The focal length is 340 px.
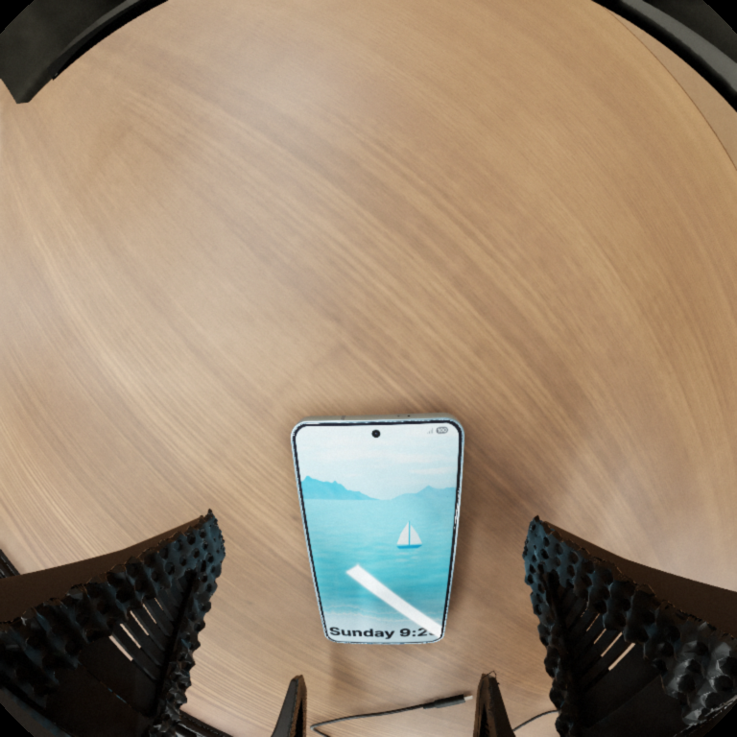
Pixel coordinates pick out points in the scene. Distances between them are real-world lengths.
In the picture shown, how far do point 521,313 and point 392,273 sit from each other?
0.06 m

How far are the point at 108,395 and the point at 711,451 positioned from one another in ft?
1.20

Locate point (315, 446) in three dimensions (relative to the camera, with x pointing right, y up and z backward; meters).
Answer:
(-0.022, -0.032, -0.136)

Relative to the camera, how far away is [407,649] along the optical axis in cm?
17.0

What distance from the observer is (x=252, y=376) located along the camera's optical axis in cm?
14.0

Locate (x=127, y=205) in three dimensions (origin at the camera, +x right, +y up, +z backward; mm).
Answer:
(-119, 80, -127)

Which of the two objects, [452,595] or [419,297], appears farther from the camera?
[452,595]

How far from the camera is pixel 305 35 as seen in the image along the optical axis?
10.9cm

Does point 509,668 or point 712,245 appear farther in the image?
point 509,668

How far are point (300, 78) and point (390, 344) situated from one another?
0.13 metres

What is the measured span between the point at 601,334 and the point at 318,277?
128 millimetres

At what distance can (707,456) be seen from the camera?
0.14 metres

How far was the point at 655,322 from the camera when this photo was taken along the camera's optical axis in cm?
12.9

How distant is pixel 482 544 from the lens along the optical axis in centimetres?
15.2

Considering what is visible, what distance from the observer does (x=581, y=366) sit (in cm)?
13.4

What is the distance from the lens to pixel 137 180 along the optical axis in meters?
0.12

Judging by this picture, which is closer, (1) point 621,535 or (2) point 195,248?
(2) point 195,248
